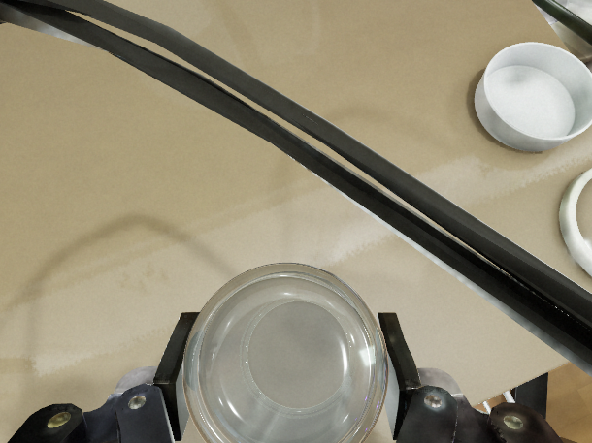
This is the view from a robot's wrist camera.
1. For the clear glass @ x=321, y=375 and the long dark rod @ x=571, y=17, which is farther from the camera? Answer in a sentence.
I think the long dark rod.
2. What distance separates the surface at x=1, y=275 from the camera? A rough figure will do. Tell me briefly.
Close to 25 centimeters.
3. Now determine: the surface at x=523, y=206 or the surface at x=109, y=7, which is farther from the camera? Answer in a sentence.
The surface at x=523, y=206 is the more distant one.
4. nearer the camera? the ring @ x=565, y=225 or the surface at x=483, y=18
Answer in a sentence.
The ring @ x=565, y=225 is in front.
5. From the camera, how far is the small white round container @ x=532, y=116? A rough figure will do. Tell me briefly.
Depth: 28 centimeters.
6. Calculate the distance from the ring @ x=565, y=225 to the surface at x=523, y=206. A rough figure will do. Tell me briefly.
Around 3 centimeters.
